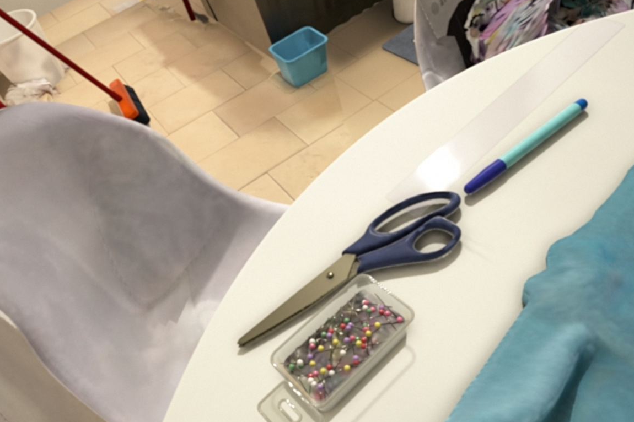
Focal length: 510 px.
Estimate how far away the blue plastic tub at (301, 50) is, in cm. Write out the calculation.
Actual size ≈ 19.4 cm
Opposite edges: (280, 69), (326, 43)
Size in the image = √((326 - 280)² + (69 - 43)²) = 53 px
Depth = focal length × actual size / size in the image = 510 × 19.4 / 53 = 186.7 cm
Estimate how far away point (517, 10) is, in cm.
88.5
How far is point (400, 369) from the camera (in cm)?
33.2
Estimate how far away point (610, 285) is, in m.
0.31
